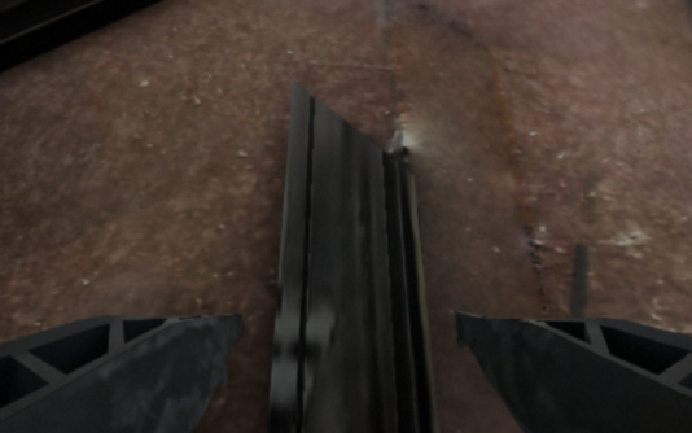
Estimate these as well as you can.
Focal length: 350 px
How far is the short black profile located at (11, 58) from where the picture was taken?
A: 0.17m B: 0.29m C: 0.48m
A
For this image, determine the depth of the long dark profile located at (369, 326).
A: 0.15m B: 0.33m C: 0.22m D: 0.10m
D
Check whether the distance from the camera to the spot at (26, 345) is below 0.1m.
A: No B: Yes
B
